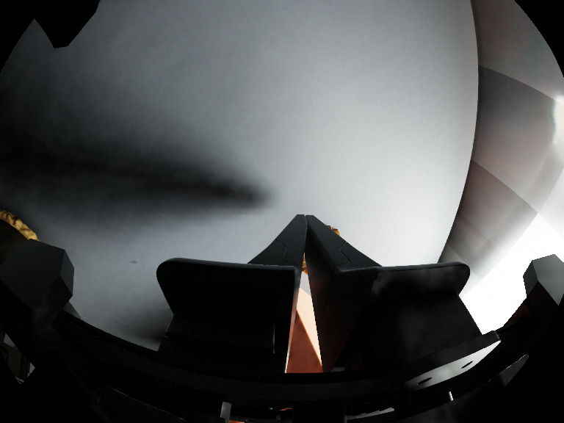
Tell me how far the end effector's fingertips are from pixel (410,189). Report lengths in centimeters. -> roughly 11.0 centimeters
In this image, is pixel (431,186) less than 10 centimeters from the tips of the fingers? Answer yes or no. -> no
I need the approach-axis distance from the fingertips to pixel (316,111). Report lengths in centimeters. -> roughly 0.6 centimeters
